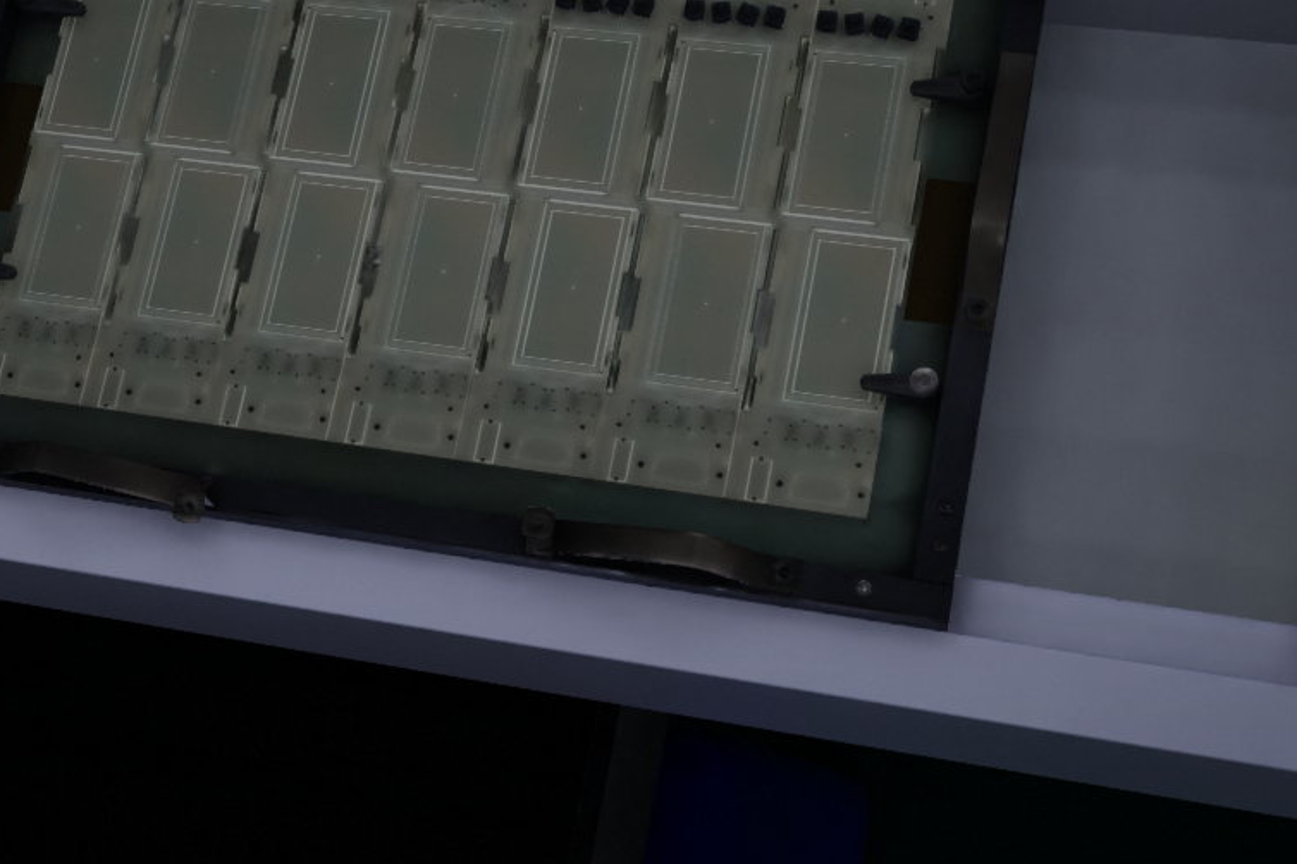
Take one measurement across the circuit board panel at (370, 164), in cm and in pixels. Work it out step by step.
True size ≈ 30.6 cm
Opposite edges: (36, 117), (913, 243)
Apparent size = √((913 − 36)² + (243 − 117)²) = 886 px
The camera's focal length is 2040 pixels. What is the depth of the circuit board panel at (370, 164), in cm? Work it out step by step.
Distance from the camera = focal length × true size / apparent size = 2040 × 30.6 / 886 = 70.5 cm
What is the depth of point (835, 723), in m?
0.66
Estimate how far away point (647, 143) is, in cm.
66.9
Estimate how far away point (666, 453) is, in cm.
64.2
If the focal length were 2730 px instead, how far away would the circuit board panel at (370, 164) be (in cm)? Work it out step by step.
Distance from the camera = focal length × true size / apparent size = 2730 × 30.6 / 886 = 94.3 cm
